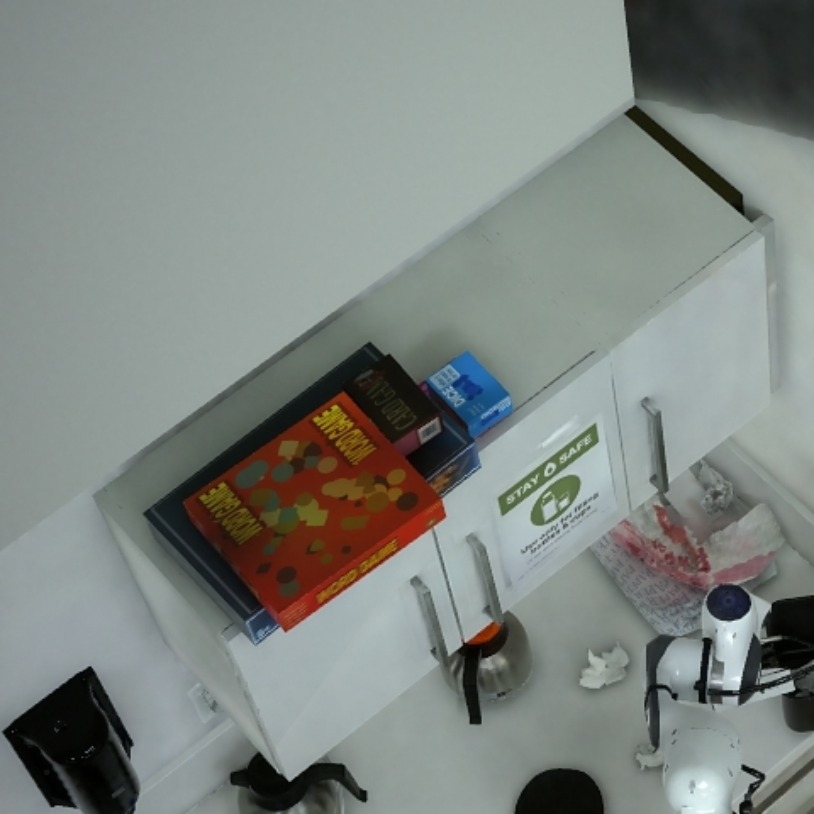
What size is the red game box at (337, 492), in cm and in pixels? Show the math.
True span ≈ 27.5 cm
Edge pixels: (232, 568), (398, 449)
Span in pixels = √((398 − 232)² + (568 − 449)²) = 204 px
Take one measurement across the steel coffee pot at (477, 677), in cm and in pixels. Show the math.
True span ≈ 15.7 cm
Edge pixels: (455, 693), (530, 641)
Span in pixels = √((530 − 455)² + (693 − 641)²) = 91 px
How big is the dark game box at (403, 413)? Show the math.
True span ≈ 13.5 cm
Edge pixels: (364, 369), (427, 441)
Span in pixels = √((427 − 364)² + (441 − 369)²) = 96 px
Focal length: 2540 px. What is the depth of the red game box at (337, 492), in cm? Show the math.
Depth = focal length × true span ÷ span in pixels = 2540 × 27.5 ÷ 204 = 342.4 cm
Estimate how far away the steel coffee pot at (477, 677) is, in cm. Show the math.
Depth = focal length × true span ÷ span in pixels = 2540 × 15.7 ÷ 91 = 438.2 cm
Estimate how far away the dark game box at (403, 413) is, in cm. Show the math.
Depth = focal length × true span ÷ span in pixels = 2540 × 13.5 ÷ 96 = 357.2 cm
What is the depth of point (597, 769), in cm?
432.9
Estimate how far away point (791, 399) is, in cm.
415.6
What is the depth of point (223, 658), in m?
3.553
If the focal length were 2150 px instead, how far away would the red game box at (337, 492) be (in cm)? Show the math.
Depth = focal length × true span ÷ span in pixels = 2150 × 27.5 ÷ 204 = 289.8 cm
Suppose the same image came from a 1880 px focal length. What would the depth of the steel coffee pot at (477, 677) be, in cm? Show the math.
Depth = focal length × true span ÷ span in pixels = 1880 × 15.7 ÷ 91 = 324.4 cm
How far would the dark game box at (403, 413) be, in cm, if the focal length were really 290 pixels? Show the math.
Depth = focal length × true span ÷ span in pixels = 290 × 13.5 ÷ 96 = 40.8 cm
